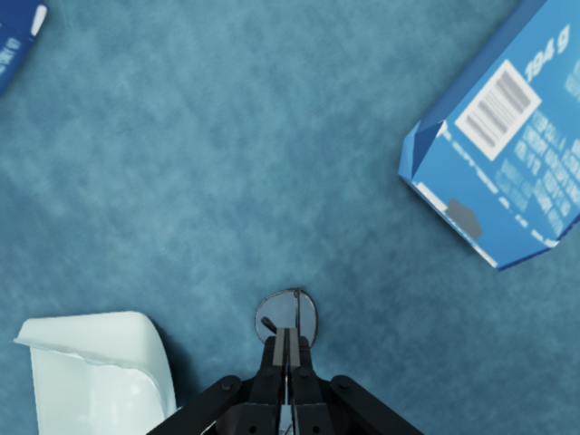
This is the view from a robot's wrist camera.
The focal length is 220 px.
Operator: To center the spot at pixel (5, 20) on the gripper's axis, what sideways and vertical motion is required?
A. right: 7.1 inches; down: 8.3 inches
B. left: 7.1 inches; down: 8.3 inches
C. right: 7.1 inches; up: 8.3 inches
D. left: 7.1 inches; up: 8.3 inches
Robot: D. left: 7.1 inches; up: 8.3 inches
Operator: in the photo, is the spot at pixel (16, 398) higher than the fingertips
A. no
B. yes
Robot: A. no
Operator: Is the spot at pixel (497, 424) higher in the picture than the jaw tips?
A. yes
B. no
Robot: B. no
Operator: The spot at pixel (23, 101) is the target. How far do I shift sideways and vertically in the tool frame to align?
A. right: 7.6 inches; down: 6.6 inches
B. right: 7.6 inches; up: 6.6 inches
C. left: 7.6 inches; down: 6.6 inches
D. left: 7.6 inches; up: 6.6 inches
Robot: D. left: 7.6 inches; up: 6.6 inches
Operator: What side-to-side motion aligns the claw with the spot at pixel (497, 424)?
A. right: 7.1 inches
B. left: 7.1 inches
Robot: A. right: 7.1 inches
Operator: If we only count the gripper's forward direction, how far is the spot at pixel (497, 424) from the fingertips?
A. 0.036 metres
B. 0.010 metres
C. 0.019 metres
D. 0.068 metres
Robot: A. 0.036 metres
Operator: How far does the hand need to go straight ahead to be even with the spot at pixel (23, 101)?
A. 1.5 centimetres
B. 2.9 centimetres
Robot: B. 2.9 centimetres
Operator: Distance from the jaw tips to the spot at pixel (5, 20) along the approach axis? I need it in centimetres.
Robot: 1.3 centimetres.
